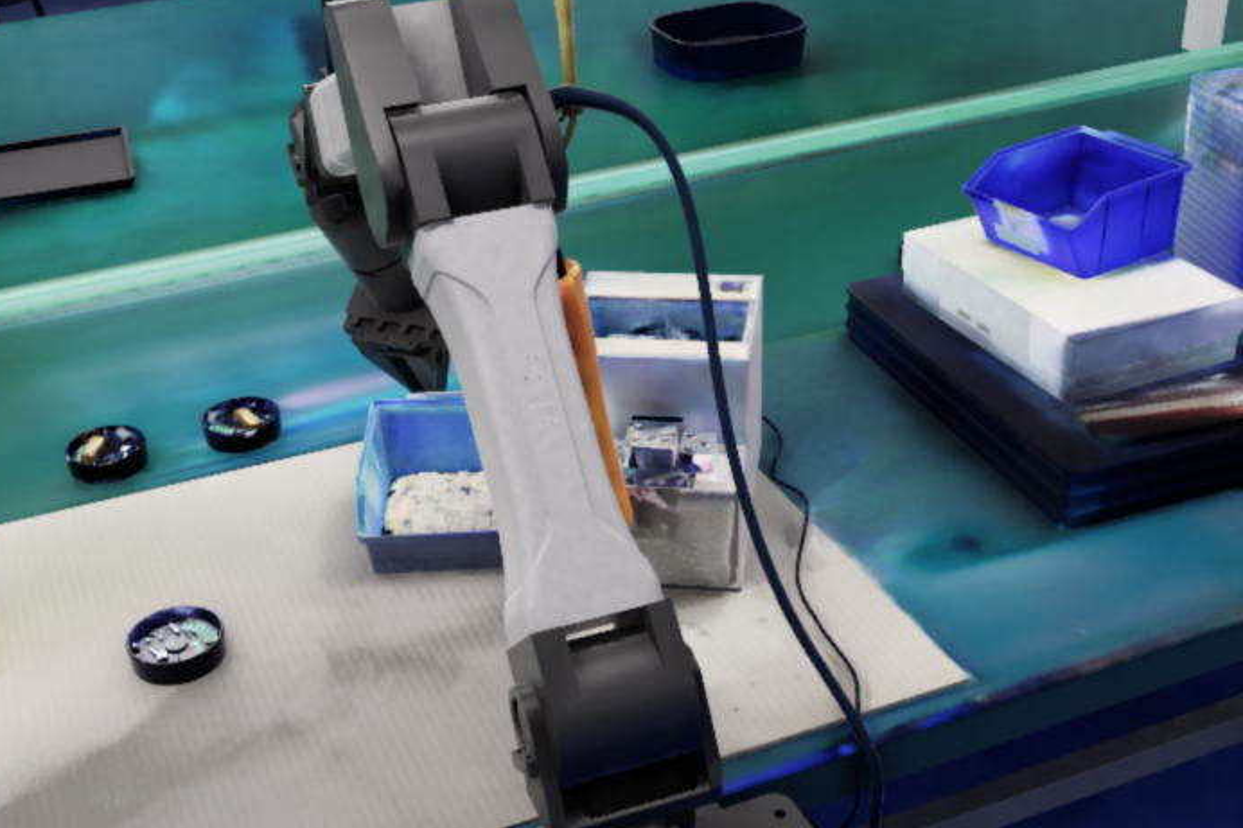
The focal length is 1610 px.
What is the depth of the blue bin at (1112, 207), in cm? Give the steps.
True size ~ 14.0 cm
Opposite edges: (982, 167), (1174, 230)
Size in the image = sqrt((1174 - 982)**2 + (230 - 167)**2) = 202 px
Depth = focal length * true size / size in the image = 1610 * 14.0 / 202 = 111.6 cm
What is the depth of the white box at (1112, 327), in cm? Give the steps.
True size ~ 23.6 cm
Opposite edges: (903, 288), (1235, 351)
Size in the image = sqrt((1235 - 903)**2 + (351 - 288)**2) = 338 px
Depth = focal length * true size / size in the image = 1610 * 23.6 / 338 = 112.4 cm
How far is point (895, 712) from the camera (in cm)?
87.8
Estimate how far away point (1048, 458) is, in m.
1.011
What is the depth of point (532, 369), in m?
0.729
